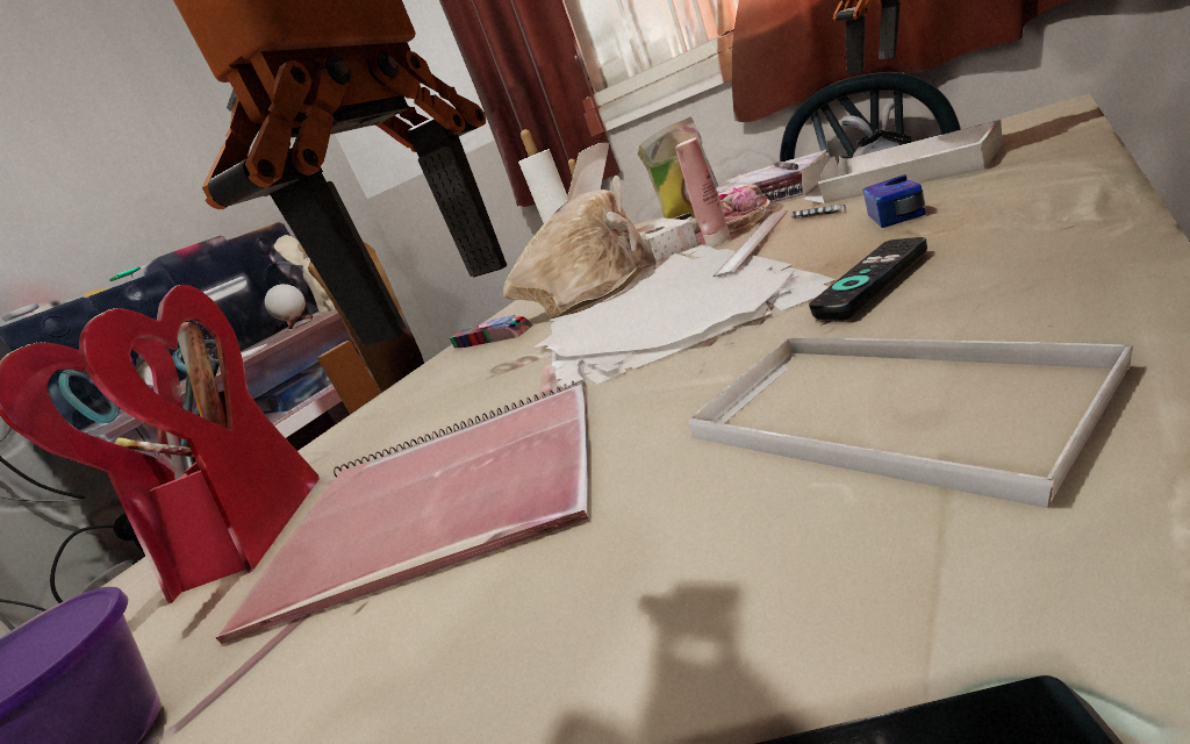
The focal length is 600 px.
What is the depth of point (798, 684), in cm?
24.7
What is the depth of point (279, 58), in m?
0.216
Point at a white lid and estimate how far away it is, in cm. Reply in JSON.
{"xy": [963, 477], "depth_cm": 30.4}
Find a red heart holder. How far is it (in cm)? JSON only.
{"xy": [220, 499], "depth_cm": 52.1}
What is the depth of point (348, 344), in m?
1.341
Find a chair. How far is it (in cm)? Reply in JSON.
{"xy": [881, 79], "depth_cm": 129.9}
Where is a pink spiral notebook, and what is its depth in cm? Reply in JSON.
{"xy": [327, 556], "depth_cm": 48.1}
